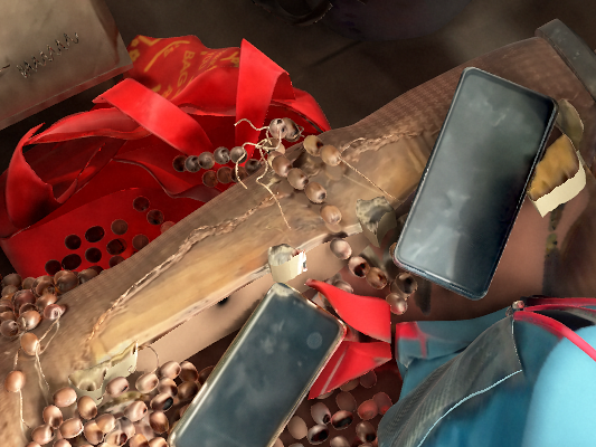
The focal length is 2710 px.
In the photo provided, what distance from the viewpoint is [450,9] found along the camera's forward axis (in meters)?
2.295

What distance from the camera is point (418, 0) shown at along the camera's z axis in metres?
2.253

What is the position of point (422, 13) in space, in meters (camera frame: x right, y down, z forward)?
(0.104, -0.176, 2.273)

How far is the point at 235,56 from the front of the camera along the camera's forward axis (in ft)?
7.000

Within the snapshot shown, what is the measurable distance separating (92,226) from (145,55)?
0.147 m

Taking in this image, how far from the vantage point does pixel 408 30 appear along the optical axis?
7.520ft

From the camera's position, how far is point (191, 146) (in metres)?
2.013

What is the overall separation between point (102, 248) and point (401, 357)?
1.335 ft

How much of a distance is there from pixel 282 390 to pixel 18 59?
44.0 centimetres

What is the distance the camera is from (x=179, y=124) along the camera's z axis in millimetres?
2008

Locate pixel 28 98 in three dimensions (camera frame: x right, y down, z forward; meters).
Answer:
(-0.215, -0.100, 2.164)

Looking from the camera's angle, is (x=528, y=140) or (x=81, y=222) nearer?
(x=528, y=140)

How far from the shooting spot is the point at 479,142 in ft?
6.148

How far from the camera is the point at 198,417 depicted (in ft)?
6.106

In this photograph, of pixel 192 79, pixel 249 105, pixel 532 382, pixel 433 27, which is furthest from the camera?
pixel 433 27

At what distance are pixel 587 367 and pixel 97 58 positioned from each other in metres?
0.562

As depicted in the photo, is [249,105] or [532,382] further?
[249,105]
